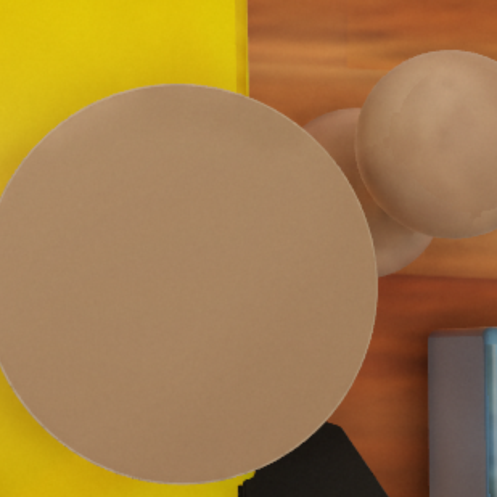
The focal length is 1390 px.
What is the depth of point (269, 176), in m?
0.101
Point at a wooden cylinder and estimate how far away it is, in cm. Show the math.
Location: (132, 333)
Opposite edges: (180, 84), (180, 483)
Apparent size = 483 - 84 = 399 px
Actual size ≈ 2.8 cm
Distance = focal length × actual size / apparent size = 1390 × 2.8 / 399 = 9.8 cm
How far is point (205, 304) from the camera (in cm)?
10.0
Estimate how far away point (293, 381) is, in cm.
9.9
